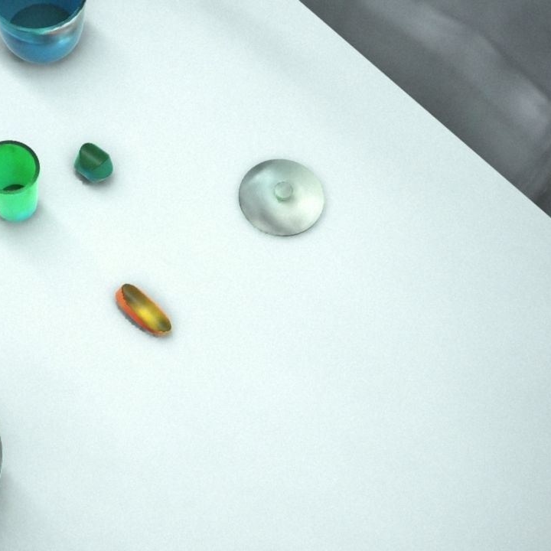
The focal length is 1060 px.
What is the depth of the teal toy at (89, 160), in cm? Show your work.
Real size ≈ 4.2 cm
Edge pixels: (78, 152), (110, 175)
Size in the image = √((110 - 78)² + (175 - 152)²) = 39 px
Distance from the camera = focal length × real size / size in the image = 1060 × 4.2 / 39 = 114.2 cm
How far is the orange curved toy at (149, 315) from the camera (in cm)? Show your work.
Real size ≈ 6.6 cm
Edge pixels: (119, 288), (168, 332)
Size in the image = √((168 - 119)² + (332 - 288)²) = 66 px
Distance from the camera = focal length × real size / size in the image = 1060 × 6.6 / 66 = 106.0 cm
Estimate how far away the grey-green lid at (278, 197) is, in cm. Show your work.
Real size ≈ 9.1 cm
Edge pixels: (238, 197), (324, 197)
Size in the image = 324 - 238 = 86 px
Distance from the camera = focal length × real size / size in the image = 1060 × 9.1 / 86 = 112.2 cm
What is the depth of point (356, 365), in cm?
105.8
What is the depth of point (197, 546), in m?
0.986
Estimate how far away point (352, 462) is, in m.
1.020
